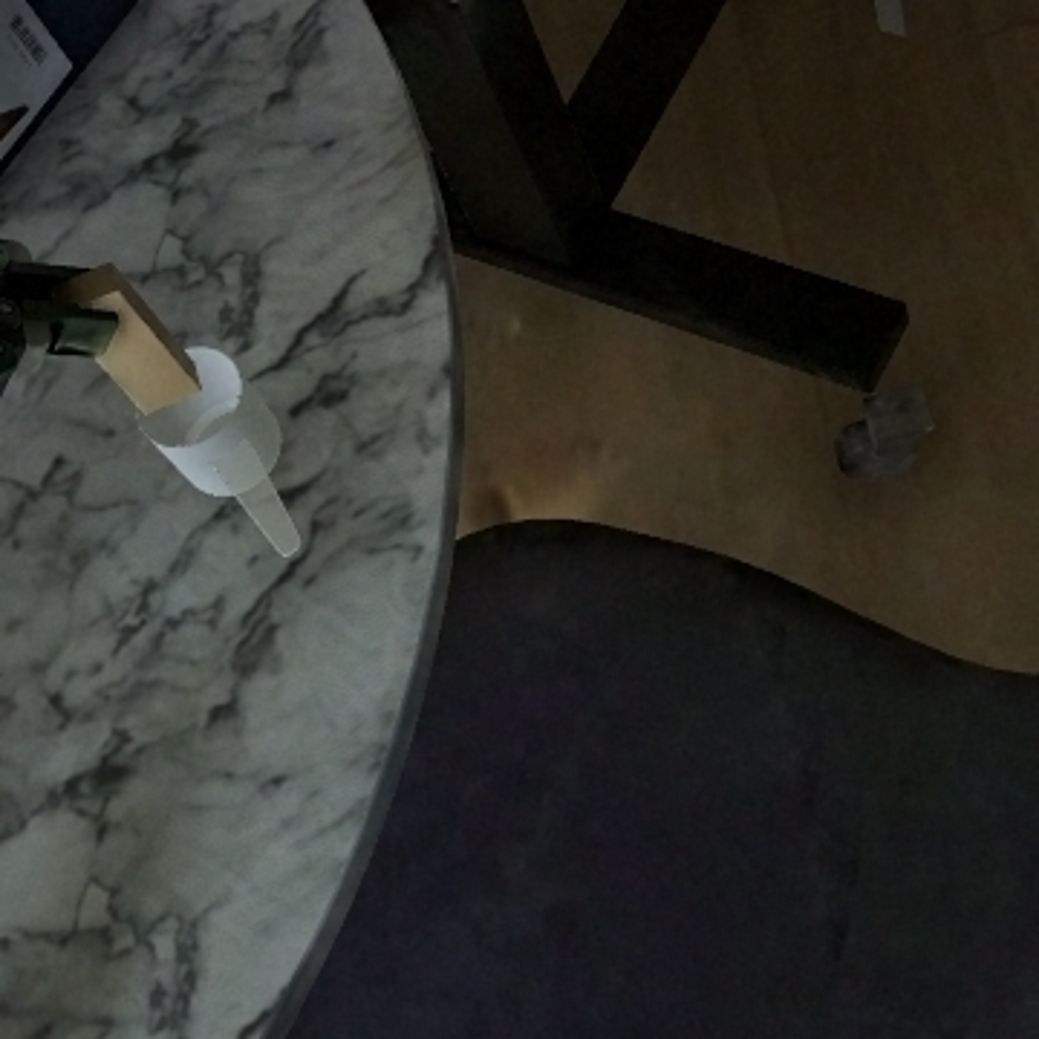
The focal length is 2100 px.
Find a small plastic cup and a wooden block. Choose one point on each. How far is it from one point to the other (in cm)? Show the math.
Small plastic cup: at (226, 431), depth ≈ 82.9 cm
Wooden block: at (151, 385), depth ≈ 80.3 cm
Difference in the image plane ≈ 3.0 cm
Depth difference = 82.9 − 80.3 = 2.6 cm
Straight-line distance = √(difference in the image plane² + depth difference²) = √(3.0² + 2.6²) = 4.0 cm
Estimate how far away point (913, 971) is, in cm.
100.1
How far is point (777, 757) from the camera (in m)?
1.067
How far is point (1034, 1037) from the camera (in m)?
0.918
